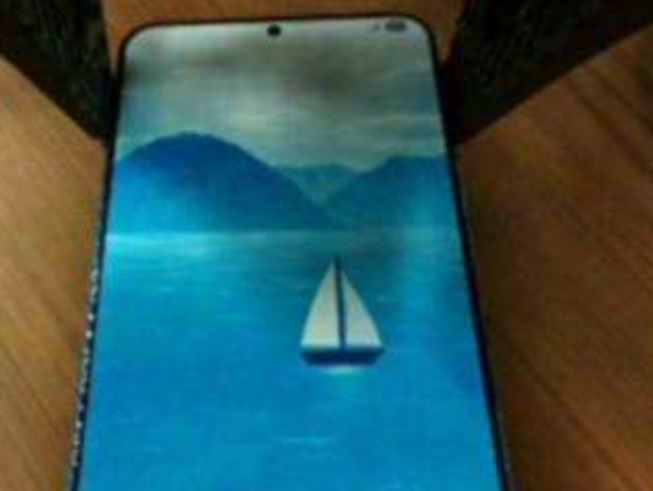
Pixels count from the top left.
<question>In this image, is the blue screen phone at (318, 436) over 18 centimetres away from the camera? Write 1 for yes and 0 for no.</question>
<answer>0</answer>
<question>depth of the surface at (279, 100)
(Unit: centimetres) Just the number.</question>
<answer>12.0</answer>
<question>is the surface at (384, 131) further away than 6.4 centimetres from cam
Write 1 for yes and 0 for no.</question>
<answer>1</answer>
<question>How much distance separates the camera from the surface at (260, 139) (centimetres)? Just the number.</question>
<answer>11.5</answer>
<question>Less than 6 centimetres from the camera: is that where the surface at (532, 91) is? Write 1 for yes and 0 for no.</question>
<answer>0</answer>
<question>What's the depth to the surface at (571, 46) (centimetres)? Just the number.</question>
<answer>9.4</answer>
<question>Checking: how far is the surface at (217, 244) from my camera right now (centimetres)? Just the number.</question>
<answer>10.2</answer>
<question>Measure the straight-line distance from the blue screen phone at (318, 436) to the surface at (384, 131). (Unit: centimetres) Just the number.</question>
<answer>6.8</answer>
